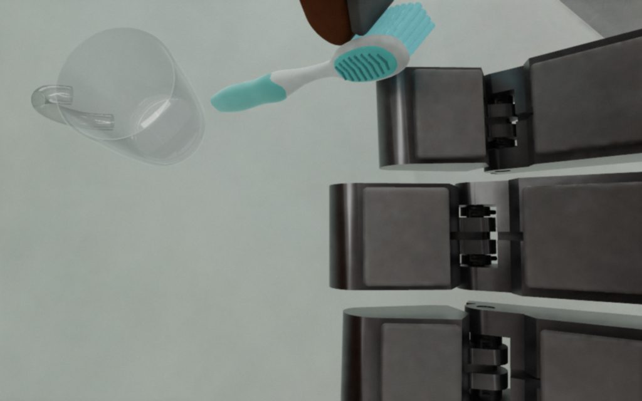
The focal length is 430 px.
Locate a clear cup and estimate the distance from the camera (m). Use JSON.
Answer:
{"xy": [115, 113], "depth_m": 0.336}

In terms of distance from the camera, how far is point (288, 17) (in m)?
0.37

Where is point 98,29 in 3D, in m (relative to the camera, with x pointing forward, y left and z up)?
(0.382, 0.198, 0.152)

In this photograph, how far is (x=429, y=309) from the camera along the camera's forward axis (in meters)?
0.12

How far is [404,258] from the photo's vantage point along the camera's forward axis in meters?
0.11

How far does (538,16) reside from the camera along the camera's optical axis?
1.174 feet

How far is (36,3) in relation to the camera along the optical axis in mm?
392

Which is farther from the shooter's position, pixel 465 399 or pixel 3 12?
pixel 3 12

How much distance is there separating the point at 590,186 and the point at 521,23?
0.31 metres

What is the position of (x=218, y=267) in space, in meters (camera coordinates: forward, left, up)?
(0.333, 0.079, -0.052)

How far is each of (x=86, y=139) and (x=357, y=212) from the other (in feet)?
1.07

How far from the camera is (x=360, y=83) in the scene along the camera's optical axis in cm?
35.6

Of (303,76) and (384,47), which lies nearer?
(384,47)

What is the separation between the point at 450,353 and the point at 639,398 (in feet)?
0.13

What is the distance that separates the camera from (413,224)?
113 mm

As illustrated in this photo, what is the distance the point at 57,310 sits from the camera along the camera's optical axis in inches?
13.15

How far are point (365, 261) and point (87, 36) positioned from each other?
0.38 metres

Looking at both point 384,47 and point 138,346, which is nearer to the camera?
point 384,47
